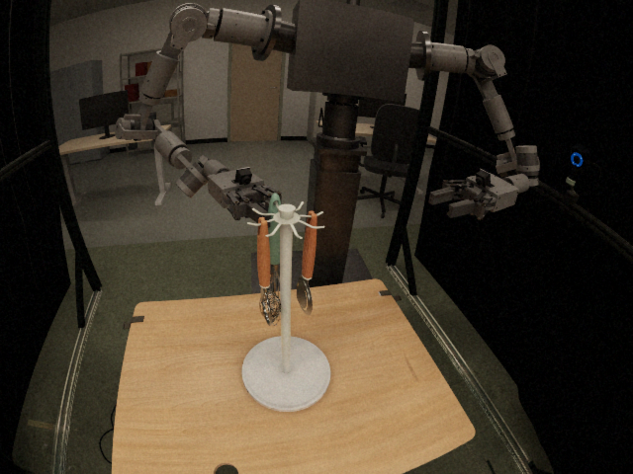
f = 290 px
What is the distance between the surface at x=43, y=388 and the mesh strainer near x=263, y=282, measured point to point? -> ~1628 mm
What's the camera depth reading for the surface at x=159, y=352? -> ~612 mm
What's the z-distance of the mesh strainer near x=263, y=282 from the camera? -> ~439 mm
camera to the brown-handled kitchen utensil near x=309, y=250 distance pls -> ~440 mm
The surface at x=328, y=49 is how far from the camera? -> ~623 mm
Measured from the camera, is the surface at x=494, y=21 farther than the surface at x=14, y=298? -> Yes
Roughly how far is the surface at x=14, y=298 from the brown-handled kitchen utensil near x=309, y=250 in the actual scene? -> ~1557 mm
